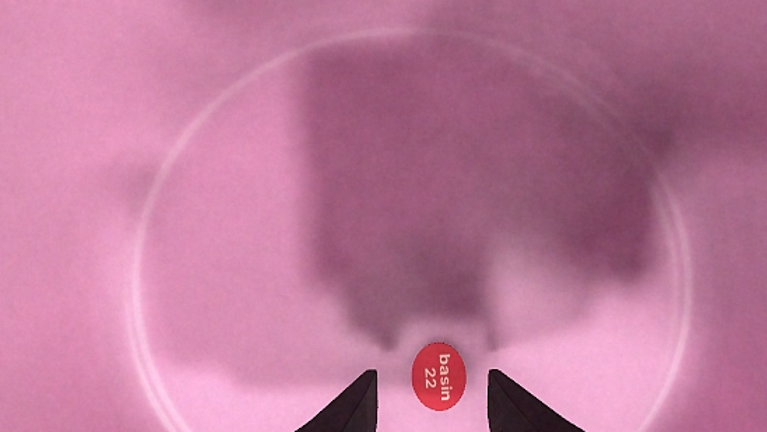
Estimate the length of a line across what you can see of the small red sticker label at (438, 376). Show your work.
Actual span: about 1.8 cm
Edges: (412, 376), (466, 376)
Span in pixels = 466 - 412 = 54 px
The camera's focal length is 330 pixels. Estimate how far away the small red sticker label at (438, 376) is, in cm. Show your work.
Distance from the camera = focal length * actual span / span in pixels = 330 * 1.8 / 54 = 11.0 cm
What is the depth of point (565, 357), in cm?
10.7
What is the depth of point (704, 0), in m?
0.061
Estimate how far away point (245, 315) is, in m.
0.105
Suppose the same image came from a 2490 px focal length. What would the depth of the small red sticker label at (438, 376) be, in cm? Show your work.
Distance from the camera = focal length * actual span / span in pixels = 2490 * 1.8 / 54 = 83.0 cm
